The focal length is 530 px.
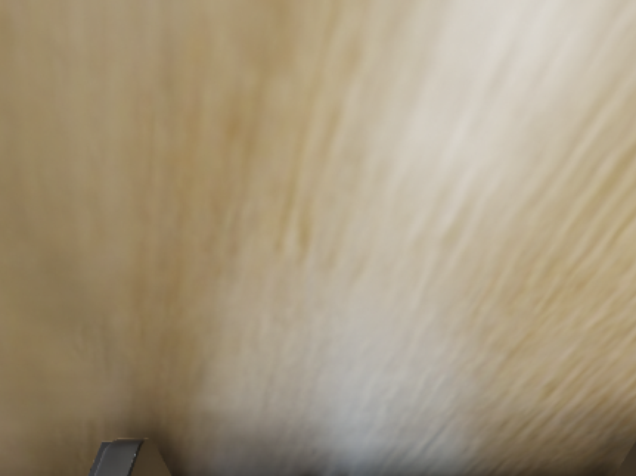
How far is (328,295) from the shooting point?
0.081m

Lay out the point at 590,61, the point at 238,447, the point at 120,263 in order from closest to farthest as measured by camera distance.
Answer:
the point at 590,61
the point at 120,263
the point at 238,447

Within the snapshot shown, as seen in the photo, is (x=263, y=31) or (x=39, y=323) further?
(x=39, y=323)

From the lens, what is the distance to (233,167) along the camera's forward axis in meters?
0.067

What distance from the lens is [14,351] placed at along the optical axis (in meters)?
0.093

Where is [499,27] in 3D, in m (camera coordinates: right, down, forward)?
(0.019, -0.022, 0.054)

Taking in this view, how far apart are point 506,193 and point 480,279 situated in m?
0.016

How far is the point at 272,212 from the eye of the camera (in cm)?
7.1

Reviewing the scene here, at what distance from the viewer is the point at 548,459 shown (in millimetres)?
110

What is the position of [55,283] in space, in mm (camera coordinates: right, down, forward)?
(-38, 7, 82)

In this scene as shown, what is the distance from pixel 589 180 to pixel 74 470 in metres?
0.116

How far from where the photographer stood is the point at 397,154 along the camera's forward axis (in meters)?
0.064

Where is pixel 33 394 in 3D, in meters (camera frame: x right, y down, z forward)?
(-0.050, 0.028, 0.101)

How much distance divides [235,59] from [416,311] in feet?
0.151

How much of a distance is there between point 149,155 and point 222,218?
0.039 ft

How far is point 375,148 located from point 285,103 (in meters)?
0.012

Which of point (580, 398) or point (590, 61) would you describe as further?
point (580, 398)

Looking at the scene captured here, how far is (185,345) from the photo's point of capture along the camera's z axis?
3.55 inches

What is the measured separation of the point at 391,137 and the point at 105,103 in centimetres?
3.3

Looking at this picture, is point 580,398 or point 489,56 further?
point 580,398

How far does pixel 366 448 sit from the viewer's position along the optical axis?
0.359 feet

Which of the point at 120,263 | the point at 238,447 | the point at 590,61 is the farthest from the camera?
the point at 238,447

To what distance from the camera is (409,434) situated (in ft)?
0.346
